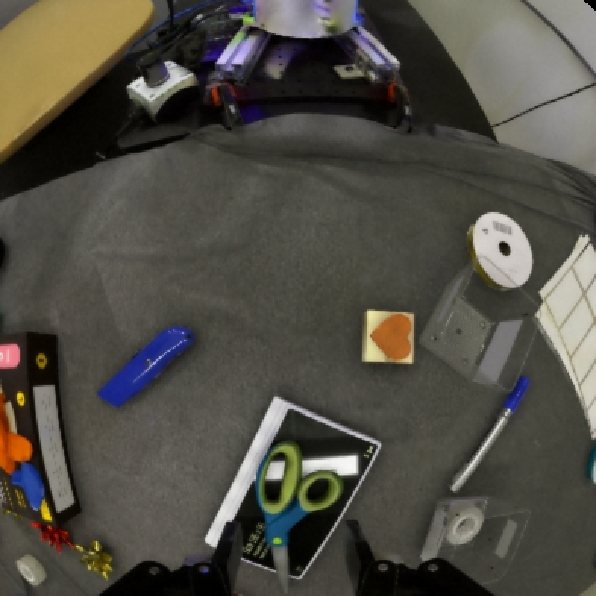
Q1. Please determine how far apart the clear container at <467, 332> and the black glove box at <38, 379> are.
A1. 503 millimetres

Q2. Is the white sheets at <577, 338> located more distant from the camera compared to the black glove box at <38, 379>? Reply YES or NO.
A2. YES

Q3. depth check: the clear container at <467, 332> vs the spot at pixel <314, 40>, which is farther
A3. the spot at pixel <314, 40>

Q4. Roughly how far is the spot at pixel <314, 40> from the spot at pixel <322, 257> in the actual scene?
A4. 421 millimetres

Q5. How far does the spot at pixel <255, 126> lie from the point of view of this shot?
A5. 346 millimetres

